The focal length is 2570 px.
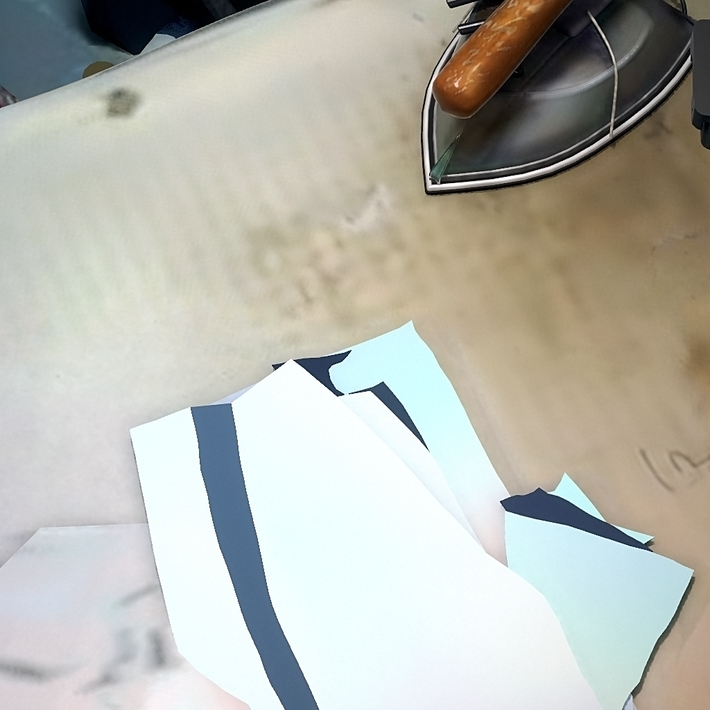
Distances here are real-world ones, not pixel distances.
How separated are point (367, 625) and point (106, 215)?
1.048 ft

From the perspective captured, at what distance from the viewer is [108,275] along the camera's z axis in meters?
1.536

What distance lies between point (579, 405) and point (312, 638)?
8.47 inches

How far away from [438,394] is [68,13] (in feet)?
2.192

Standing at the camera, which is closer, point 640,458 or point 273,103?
point 640,458

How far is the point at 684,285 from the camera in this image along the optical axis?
1.528 m

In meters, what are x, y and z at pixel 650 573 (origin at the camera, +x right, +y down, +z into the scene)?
(0.163, 0.121, 1.422)

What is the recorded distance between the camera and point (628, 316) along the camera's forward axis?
151.7 cm

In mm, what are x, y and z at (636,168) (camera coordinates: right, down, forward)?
(172, -114, 1572)

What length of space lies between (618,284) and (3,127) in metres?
0.392

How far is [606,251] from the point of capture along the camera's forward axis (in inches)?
60.67

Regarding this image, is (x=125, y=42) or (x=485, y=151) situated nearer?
(x=485, y=151)

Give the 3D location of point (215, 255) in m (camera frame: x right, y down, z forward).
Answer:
(-0.083, -0.060, 1.542)

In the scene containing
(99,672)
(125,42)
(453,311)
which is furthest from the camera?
(125,42)

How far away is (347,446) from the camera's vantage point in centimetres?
146.3

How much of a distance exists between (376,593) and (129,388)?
198 millimetres

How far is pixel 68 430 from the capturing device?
1480 millimetres

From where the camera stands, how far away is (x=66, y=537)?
143.3cm

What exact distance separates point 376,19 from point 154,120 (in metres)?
0.159

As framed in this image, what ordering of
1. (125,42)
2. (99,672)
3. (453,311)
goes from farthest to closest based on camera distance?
1. (125,42)
2. (453,311)
3. (99,672)

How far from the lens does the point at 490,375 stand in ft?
4.910

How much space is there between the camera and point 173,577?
4.664 ft

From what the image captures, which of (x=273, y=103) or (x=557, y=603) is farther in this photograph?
(x=273, y=103)
